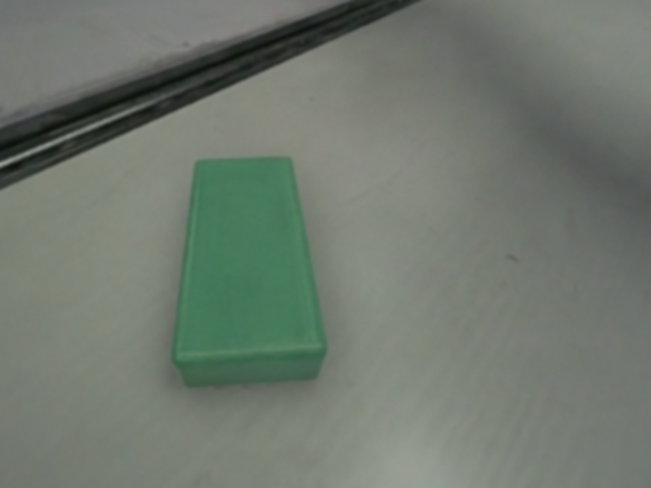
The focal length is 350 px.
If I'm looking through this camera, how far away is the green wood block at pixel (222, 282)? A rough figure will do. Say it as you would aloud. Answer: seven centimetres
I want to know how far the surface at (99, 130) is from the green wood block at pixel (222, 282). A rough figure will do. Say it as you would aloud. Answer: fourteen centimetres
Camera-to-surface at (458, 388) range? A rough figure will do. Say it as you would aloud. Answer: nine centimetres
what's the real distance the surface at (638, 321) to the surface at (342, 267)
A rough figure will do. Say it as you would aloud. Answer: seven centimetres
Between the surface at (638, 321) and the surface at (99, 130), which is further from where the shot was taken? Answer: the surface at (99, 130)
Please tell me the depth of the surface at (342, 267) as seen from the camera. A rough figure will do. Say it as you would aloud. Answer: ten centimetres
